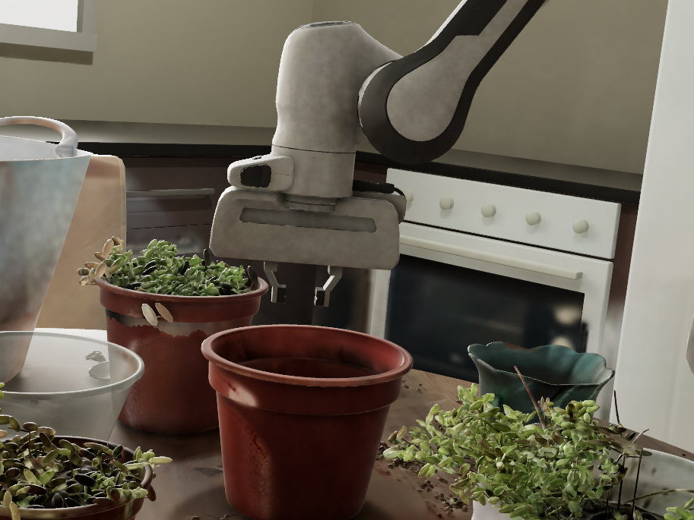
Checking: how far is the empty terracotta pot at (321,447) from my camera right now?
69.1 cm
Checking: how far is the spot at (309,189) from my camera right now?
104.4 cm
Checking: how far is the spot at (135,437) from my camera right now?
85.6 cm
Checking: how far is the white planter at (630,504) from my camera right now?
64.2 cm
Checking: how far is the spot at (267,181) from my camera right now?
104.7 cm
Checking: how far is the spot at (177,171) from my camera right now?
244.1 cm
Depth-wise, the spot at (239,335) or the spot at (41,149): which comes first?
The spot at (239,335)
